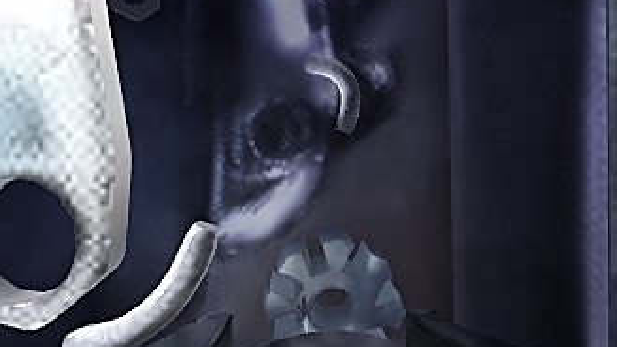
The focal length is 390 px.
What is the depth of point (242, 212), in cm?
10.1
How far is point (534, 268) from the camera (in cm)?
6.6
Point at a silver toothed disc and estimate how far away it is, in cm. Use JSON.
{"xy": [361, 308], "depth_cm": 8.8}
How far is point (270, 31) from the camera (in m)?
0.10
